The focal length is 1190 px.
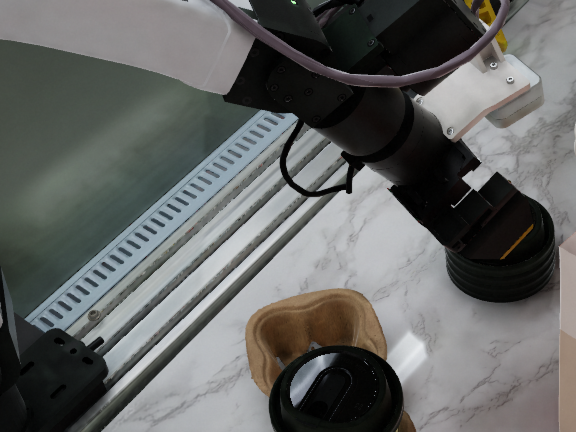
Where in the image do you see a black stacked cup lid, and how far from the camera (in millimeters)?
[483,298], 981 millimeters

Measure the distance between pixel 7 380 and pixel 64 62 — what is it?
0.536 metres

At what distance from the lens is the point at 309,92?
740 millimetres

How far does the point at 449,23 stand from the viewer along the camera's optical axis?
0.752 meters

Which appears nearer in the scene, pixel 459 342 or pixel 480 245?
pixel 480 245

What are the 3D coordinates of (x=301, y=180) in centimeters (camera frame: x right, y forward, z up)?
(1.3, 111.8, 3.3)

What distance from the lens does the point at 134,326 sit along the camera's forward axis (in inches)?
40.65

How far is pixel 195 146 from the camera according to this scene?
1172 mm

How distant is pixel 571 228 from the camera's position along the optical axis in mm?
1025

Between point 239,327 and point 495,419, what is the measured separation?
22.9cm

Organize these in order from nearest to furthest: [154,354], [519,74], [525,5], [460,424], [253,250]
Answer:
1. [519,74]
2. [460,424]
3. [154,354]
4. [253,250]
5. [525,5]

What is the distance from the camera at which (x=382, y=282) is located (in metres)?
1.013

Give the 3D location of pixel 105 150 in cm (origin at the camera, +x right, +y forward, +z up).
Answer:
(-18.3, 118.8, 6.6)

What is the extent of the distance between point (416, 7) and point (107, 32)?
0.639 feet

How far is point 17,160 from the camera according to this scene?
119.7 cm

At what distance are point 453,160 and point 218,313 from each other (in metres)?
0.275

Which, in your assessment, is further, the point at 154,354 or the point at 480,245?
the point at 154,354

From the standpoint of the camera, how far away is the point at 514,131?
44.10 inches
